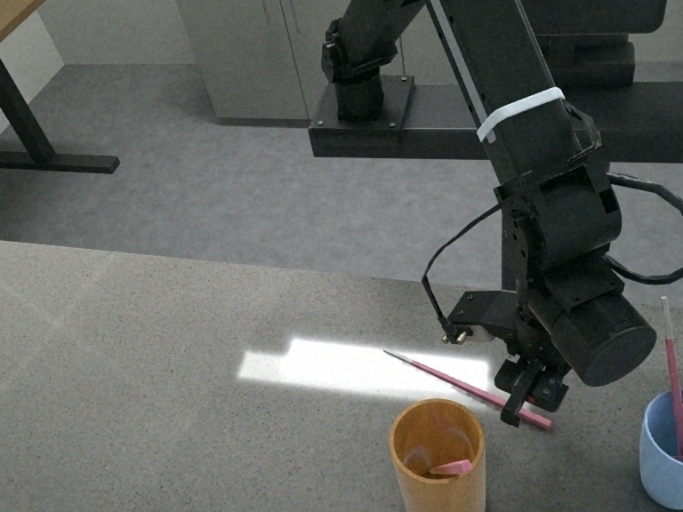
measured depth of the stick seen at x=484, y=396: 0.764 metres
pixel x=403, y=251 camera range: 2.197 metres
nearer to lens (pixel x=476, y=90 / pixel x=181, y=276): pixel x=476, y=90
pixel x=541, y=295 distance from lens: 0.529 metres
pixel x=296, y=491 or pixel x=290, y=367 farther away: pixel x=290, y=367
line length the stick seen at x=484, y=396 to pixel x=181, y=276: 0.459 metres
